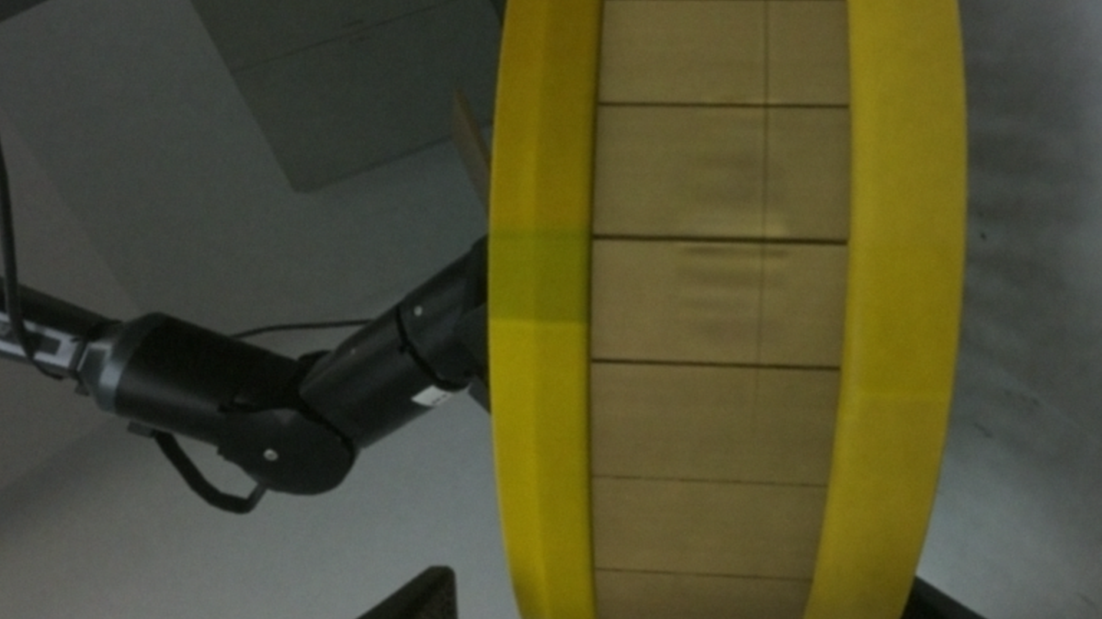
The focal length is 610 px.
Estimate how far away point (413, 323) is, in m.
0.295
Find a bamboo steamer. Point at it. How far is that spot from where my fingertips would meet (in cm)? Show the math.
Where the fingertips would meet: pixel (664, 610), depth ≈ 14.6 cm
Bamboo steamer: pixel (746, 332), depth ≈ 8.5 cm
Forward = object depth − fingertip depth = 8.5 − 14.6 = -6.1 cm
Right of the fingertips ≈ 0.9 cm
Down from the fingertips ≈ -6.6 cm
Total distance = √(forward² + right² + down²) = √((-6.1)² + 0.9² + (-6.6)²) = 9.0 cm
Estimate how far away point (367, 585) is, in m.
0.890
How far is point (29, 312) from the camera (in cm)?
29.4
